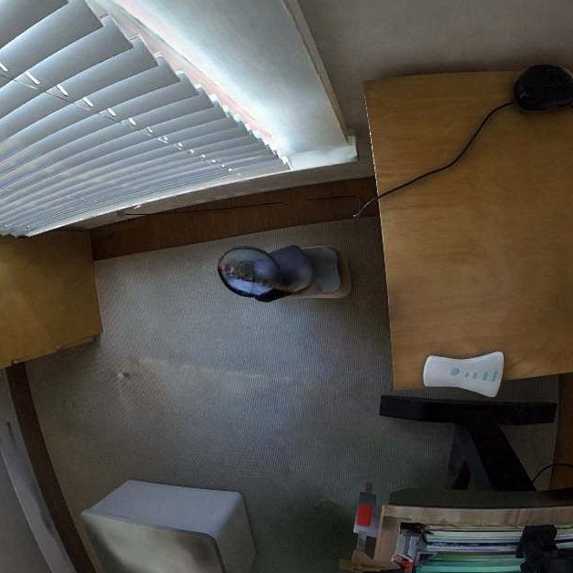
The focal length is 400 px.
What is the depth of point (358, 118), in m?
0.779
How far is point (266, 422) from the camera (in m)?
1.456
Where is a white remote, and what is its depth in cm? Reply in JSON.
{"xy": [485, 378], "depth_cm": 53.0}
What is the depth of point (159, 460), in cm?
158.7
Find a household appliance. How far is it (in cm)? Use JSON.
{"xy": [316, 277], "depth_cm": 117.5}
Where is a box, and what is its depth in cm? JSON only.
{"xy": [178, 550], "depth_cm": 120.7}
